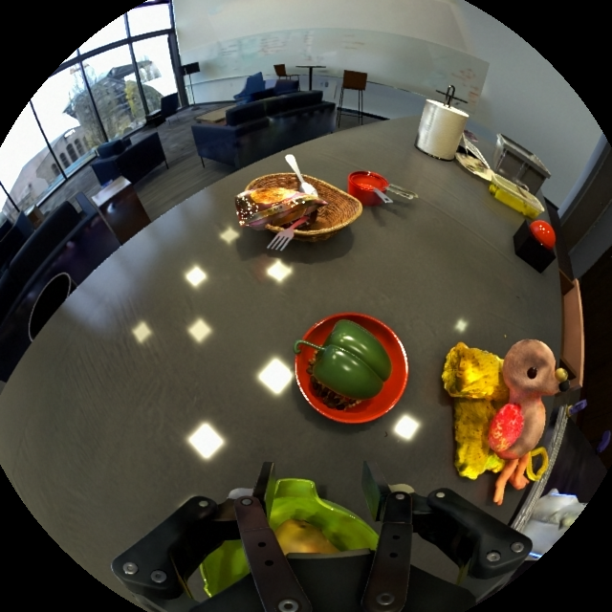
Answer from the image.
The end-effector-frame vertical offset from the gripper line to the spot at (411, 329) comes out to 8.8 cm up.
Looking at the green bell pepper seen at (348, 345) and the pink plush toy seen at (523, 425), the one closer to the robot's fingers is the green bell pepper.
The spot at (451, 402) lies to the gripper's right.
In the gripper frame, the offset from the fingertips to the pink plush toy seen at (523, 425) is 26.0 cm right, 3.8 cm down and 5.9 cm forward.
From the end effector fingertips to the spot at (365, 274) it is 32.6 cm.
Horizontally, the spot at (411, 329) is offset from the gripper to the right.
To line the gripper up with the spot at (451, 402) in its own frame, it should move 20.5 cm right and 2.1 cm down.
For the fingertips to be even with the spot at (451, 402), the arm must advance 16.2 cm.
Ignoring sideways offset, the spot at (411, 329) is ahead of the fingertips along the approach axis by 21.2 cm.
